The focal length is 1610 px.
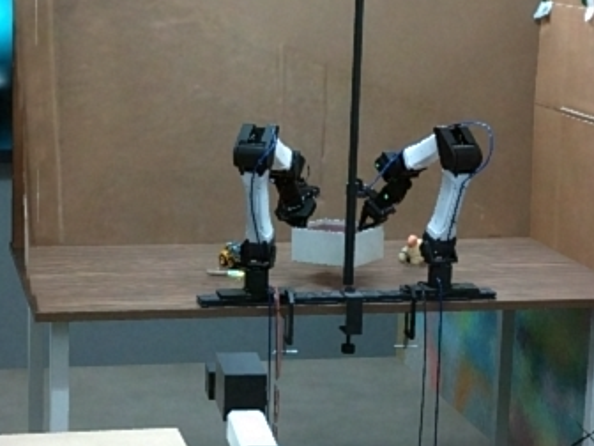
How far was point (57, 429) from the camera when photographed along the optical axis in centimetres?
416.6

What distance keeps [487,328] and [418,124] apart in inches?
36.13

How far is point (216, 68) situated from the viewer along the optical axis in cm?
480.1

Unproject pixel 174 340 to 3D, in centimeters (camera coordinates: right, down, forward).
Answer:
(-48.2, 46.2, 632.8)

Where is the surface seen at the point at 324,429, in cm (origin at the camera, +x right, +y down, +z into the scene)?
(9.5, 71.4, 560.6)

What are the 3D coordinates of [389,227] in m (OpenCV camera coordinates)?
(0.289, 0.014, 5.038)

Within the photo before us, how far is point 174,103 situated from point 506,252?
43.41 inches

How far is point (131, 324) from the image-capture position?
627.4cm

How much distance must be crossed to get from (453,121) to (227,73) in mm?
737

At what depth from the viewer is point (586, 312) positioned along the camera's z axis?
4778mm

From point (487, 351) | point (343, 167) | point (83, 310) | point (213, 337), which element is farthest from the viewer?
point (213, 337)

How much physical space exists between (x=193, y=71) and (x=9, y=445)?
1971mm

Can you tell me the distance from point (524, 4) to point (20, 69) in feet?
5.125

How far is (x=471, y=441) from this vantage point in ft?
18.156

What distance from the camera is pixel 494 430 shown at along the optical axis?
5260 mm

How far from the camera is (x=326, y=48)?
487.6cm

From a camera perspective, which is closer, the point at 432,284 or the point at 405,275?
the point at 432,284

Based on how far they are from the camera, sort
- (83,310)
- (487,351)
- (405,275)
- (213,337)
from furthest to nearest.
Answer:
1. (213,337)
2. (487,351)
3. (405,275)
4. (83,310)

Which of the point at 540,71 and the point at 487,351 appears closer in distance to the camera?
the point at 540,71

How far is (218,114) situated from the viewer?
482.9 cm

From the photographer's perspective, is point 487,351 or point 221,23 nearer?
point 221,23

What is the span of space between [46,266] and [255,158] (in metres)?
0.827

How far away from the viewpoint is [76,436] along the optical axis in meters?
3.098
